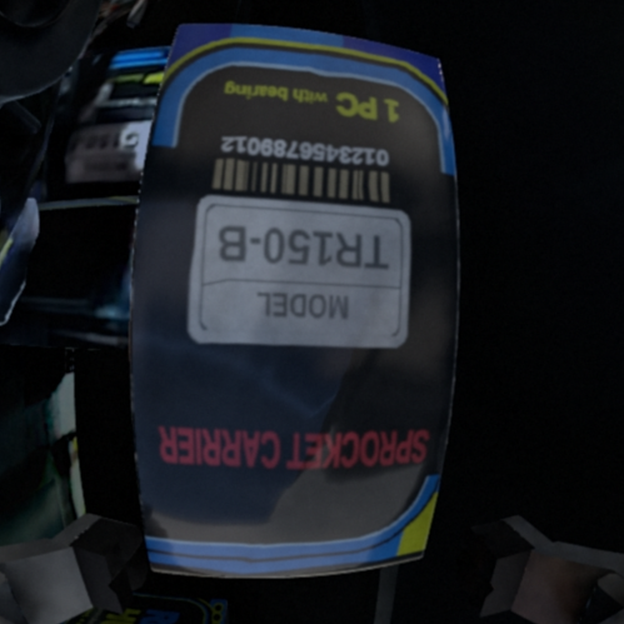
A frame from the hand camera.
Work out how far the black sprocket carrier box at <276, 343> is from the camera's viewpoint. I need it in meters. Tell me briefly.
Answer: I'd say 0.073 m.
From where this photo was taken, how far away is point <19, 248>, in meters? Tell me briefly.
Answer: Estimated at 0.095 m.
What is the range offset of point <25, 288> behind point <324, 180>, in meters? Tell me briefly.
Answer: Around 0.028 m deeper.
